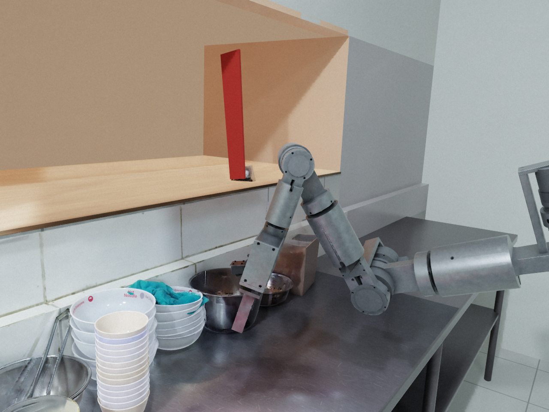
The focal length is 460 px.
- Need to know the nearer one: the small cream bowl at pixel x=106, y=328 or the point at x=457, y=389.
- the small cream bowl at pixel x=106, y=328
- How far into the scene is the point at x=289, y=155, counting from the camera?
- 0.79 m
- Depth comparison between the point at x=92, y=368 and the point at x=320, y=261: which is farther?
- the point at x=320, y=261
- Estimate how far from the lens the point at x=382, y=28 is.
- 2.18 m
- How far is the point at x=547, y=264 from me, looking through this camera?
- 0.77 m
